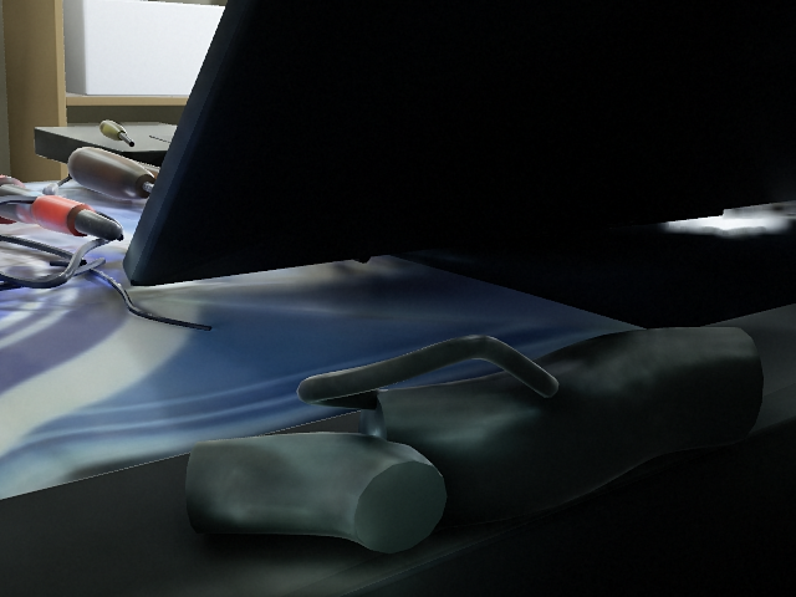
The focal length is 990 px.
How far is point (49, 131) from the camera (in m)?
0.949
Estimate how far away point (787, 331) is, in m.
0.446
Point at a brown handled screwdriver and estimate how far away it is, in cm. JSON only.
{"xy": [92, 172], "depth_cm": 73.4}
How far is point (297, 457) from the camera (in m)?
0.229
